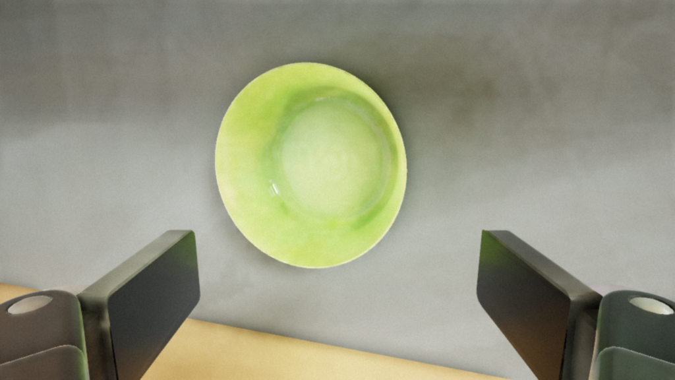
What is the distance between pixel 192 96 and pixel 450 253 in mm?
222

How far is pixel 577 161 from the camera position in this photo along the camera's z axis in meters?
0.211

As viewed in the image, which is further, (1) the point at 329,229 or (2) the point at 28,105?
(2) the point at 28,105

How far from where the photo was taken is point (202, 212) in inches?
11.59

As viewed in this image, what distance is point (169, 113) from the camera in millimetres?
287

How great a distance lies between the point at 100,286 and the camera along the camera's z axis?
65 mm

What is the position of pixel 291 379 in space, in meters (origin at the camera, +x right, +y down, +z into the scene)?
(-0.031, 0.128, 0.245)

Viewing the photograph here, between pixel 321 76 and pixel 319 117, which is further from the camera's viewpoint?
pixel 319 117

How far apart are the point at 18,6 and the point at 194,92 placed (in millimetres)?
189

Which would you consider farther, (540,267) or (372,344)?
(372,344)

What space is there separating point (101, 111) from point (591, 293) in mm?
354

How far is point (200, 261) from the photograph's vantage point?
30.4 centimetres

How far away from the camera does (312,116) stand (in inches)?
9.93

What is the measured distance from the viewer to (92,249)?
33.8 cm

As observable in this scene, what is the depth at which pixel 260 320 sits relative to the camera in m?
0.297

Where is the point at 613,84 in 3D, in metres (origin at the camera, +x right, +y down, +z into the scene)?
(0.152, -0.058, 0.199)

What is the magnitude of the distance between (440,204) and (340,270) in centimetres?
8.8

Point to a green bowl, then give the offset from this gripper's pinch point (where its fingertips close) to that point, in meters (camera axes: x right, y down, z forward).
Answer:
(343, 152), offset (0.004, -0.045, 0.138)
